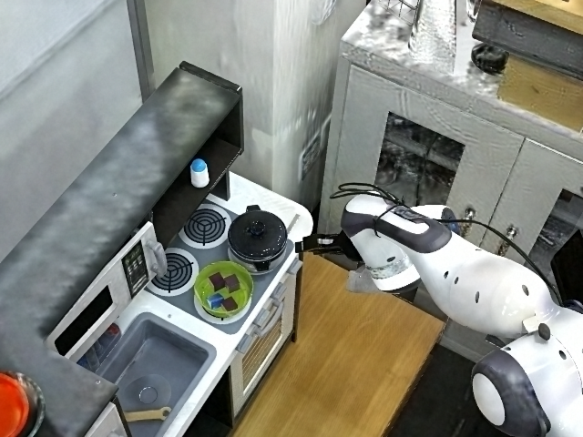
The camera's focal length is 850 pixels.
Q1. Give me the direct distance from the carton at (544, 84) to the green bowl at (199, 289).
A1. Roughly 0.81 m.

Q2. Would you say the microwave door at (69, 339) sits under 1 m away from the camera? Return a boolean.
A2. false

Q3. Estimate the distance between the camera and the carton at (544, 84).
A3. Depth: 1.71 m.

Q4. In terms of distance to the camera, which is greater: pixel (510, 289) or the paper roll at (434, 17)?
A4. The paper roll at (434, 17) is further away.

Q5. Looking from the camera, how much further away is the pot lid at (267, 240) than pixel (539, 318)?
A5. Looks like 0.63 m.

